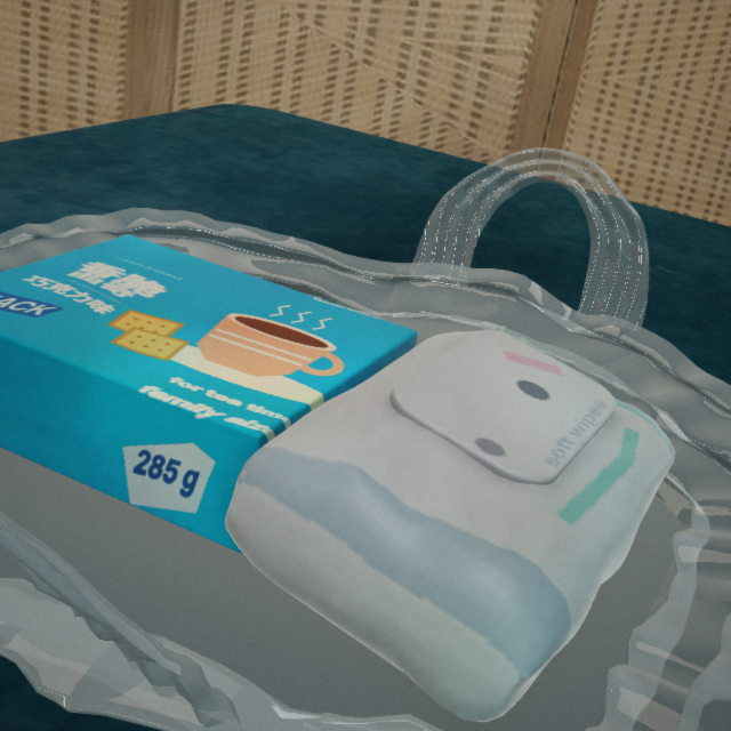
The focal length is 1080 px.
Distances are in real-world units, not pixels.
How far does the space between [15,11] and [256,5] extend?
28.1cm

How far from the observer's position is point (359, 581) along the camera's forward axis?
0.325 m

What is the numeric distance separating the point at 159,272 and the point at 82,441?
115 mm

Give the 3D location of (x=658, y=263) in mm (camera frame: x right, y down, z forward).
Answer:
(240, -84, 884)

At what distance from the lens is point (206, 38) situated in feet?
4.402

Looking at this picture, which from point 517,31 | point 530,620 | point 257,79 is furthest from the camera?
point 257,79

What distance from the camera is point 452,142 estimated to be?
1257 millimetres

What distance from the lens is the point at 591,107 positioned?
123.6 cm

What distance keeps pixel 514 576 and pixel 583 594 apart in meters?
0.028

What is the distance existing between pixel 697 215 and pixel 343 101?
49.9 centimetres

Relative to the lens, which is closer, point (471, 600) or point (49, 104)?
point (471, 600)

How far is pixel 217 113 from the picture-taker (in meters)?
1.137

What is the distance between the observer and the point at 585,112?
4.047 ft

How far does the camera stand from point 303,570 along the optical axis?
334 millimetres

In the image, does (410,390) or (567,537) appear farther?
(410,390)

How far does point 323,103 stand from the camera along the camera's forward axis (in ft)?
4.287

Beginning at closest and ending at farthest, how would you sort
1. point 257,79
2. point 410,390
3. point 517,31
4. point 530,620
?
point 530,620 < point 410,390 < point 517,31 < point 257,79

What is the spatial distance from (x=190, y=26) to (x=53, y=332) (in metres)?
1.030

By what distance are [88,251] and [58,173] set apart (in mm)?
363

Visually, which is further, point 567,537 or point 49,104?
point 49,104

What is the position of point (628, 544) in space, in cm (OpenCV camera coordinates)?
(9.3, 6.3, 38.3)

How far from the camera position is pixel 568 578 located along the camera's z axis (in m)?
0.323

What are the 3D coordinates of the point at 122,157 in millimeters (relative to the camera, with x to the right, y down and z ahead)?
(-203, -175, 905)
